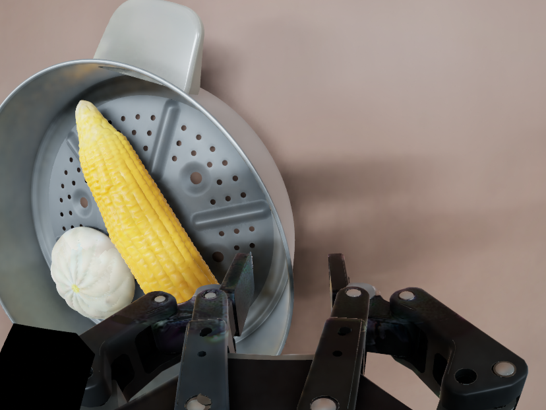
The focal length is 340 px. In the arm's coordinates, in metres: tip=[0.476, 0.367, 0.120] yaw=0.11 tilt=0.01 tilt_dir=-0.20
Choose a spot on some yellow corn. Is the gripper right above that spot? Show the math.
Yellow corn: at (136, 225)
Spot straight below the gripper: (298, 218)
Error right in the picture ≈ -0.099 m
Error up in the picture ≈ 0.016 m, after correcting for the viewing angle (in raw pixels, the point is below the landing spot)
Picture right, in the arm's axes = (cos(yaw), sin(yaw)) = (cos(0.11), sin(0.11)) = (0.994, 0.110)
Picture up, in the arm's axes = (-sin(yaw), cos(yaw)) = (-0.110, 0.994)
Move = error right * picture right + error up * picture up = -0.099 * (0.994, 0.110) + 0.016 * (-0.110, 0.994) = (-0.100, 0.005) m
New position = tip + move = (0.476, 0.367) + (-0.100, 0.005) = (0.376, 0.372) m
Length of the move = sqrt((-0.100)^2 + 0.005^2) = 0.100 m
Lined up (within 0.02 m)? 0.100 >= 0.02, so no
